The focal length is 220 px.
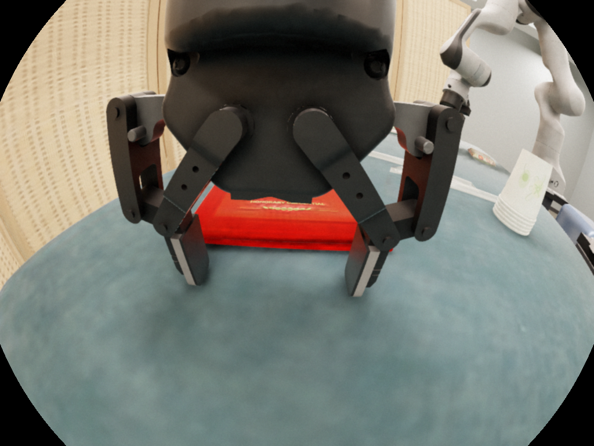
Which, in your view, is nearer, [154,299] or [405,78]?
[154,299]

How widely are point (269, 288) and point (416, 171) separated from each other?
0.099 m

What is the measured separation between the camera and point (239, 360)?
86mm

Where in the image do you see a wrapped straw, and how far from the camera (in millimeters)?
(482, 194), 258 millimeters

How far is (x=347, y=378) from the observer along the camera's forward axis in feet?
0.267

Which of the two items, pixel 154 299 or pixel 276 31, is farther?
pixel 154 299

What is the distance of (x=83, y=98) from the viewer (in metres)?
0.264

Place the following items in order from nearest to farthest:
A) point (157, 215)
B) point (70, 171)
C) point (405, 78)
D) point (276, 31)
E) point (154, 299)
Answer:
point (276, 31) → point (157, 215) → point (154, 299) → point (70, 171) → point (405, 78)

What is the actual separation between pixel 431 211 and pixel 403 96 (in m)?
1.394

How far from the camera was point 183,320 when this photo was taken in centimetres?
9.9

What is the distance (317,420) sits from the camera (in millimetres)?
65

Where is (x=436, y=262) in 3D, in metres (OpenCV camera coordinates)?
(0.108, 0.031, 0.146)

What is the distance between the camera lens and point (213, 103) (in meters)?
0.060

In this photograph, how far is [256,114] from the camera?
63mm

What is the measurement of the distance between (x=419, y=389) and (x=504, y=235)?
0.231 meters

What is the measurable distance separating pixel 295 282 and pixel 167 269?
8.5cm

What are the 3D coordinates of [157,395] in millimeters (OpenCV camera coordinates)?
(-63, 77, 63)

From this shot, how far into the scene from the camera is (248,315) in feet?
0.353
